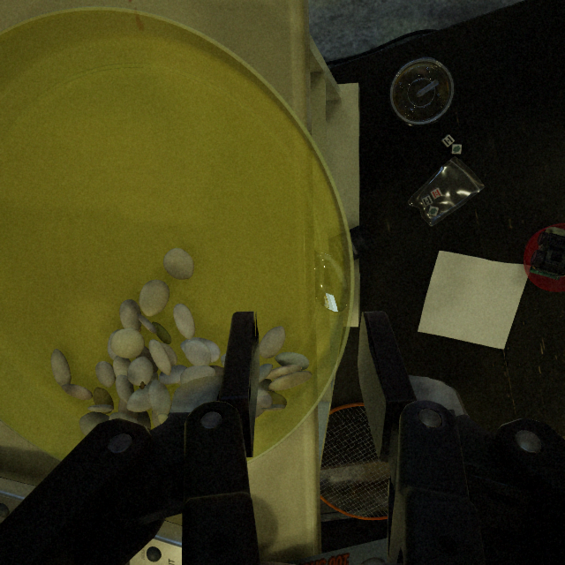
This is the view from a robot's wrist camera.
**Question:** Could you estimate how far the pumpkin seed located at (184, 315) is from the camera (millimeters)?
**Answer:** Maybe 203 mm.

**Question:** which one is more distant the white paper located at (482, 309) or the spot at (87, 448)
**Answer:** The white paper located at (482, 309) is deeper.

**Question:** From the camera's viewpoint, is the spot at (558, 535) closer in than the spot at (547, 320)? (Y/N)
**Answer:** Y.

